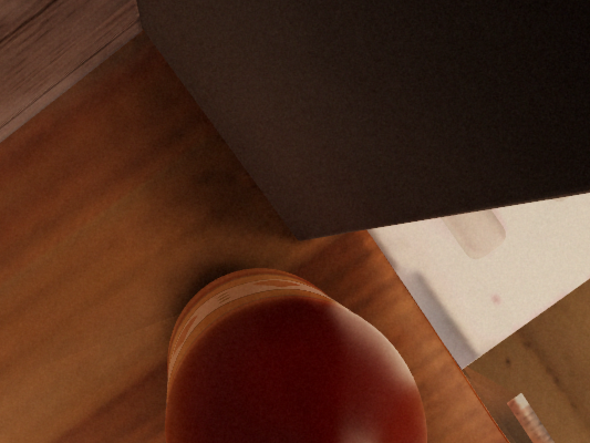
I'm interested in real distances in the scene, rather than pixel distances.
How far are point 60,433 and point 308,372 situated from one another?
0.090 metres

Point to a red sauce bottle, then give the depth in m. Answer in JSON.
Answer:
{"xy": [298, 411], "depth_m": 0.104}

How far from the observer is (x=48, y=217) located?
0.601ft

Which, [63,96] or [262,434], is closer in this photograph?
[262,434]

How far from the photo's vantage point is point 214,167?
18.7 cm

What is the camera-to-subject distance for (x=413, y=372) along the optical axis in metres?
0.191

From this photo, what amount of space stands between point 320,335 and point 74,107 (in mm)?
86

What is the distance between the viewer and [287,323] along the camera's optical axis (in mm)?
119

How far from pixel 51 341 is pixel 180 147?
0.043 meters

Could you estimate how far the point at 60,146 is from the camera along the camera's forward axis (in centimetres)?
18.3

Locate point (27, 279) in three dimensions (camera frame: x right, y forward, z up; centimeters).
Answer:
(-4.9, 18.3, -1.1)

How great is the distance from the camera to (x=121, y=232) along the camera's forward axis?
0.607ft

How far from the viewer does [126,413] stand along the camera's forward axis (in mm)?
186

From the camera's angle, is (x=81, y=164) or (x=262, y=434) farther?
(x=81, y=164)

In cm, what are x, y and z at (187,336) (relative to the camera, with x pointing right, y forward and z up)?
(-1.5, 14.4, -1.6)

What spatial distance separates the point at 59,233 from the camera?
18.4 cm

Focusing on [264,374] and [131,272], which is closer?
[264,374]

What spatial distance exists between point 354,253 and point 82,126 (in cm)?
5.5
